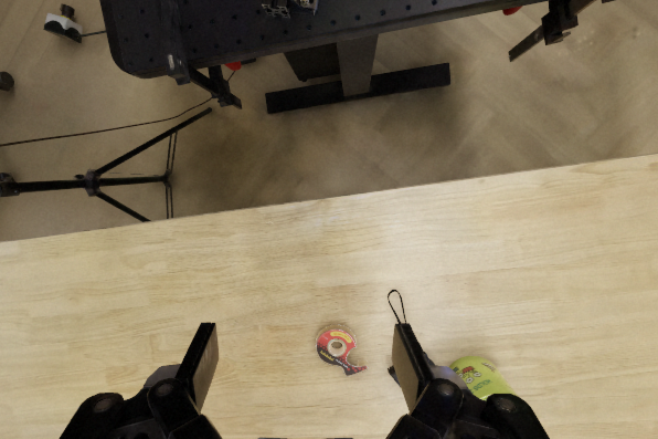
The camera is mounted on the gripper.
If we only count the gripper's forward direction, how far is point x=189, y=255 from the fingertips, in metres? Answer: 0.362 m
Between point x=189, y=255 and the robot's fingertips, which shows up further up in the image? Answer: Point x=189, y=255
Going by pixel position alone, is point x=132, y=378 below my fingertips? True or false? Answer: True
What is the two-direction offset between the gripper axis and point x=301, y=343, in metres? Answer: 0.009 m left, then 0.263 m down
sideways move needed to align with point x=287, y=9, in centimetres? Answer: 2.3 cm left
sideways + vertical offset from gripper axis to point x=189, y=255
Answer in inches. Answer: 7.5 in left, then 5.1 in down
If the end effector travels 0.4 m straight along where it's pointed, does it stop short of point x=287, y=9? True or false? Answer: False
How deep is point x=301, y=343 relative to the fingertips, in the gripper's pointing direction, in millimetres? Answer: 316 mm
